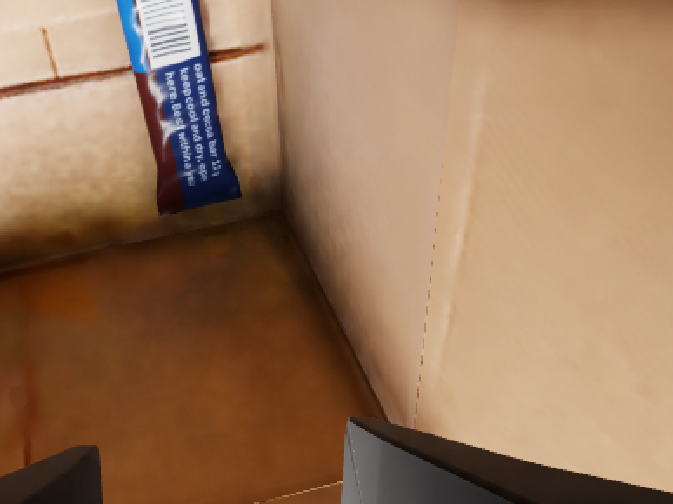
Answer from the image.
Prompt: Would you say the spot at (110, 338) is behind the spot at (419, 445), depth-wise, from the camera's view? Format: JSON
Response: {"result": true}

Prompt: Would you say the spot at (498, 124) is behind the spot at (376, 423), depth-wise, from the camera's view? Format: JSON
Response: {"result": true}

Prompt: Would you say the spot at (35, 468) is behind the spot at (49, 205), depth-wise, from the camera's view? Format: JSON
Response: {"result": false}

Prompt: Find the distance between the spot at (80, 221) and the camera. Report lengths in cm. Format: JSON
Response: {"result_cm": 24.2}

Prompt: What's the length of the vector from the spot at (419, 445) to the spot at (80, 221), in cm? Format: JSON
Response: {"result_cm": 20.6}

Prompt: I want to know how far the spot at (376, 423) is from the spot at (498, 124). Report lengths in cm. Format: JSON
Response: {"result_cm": 5.6}

